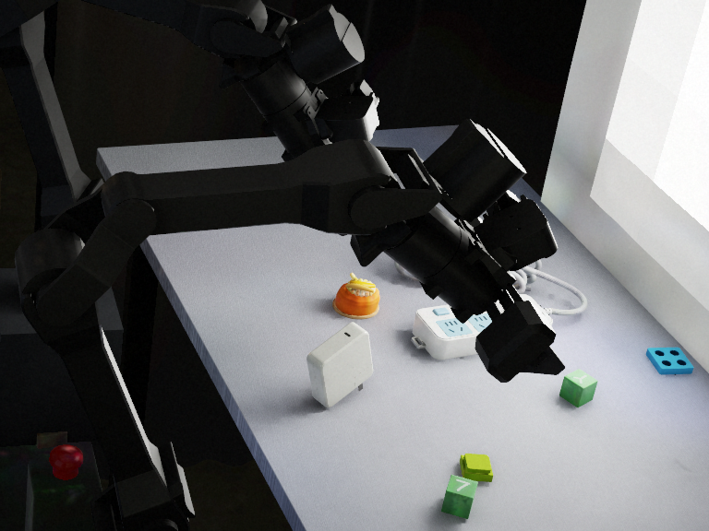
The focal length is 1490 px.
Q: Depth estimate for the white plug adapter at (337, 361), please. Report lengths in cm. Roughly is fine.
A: 163 centimeters from the camera.
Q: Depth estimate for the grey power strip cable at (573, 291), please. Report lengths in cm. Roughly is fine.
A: 192 centimeters from the camera.
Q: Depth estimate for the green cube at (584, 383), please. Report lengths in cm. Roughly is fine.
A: 173 centimeters from the camera.
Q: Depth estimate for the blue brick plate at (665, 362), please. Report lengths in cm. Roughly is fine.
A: 184 centimeters from the camera.
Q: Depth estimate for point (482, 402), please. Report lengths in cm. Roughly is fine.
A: 172 centimeters from the camera.
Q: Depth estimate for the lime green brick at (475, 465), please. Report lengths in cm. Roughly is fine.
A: 159 centimeters from the camera.
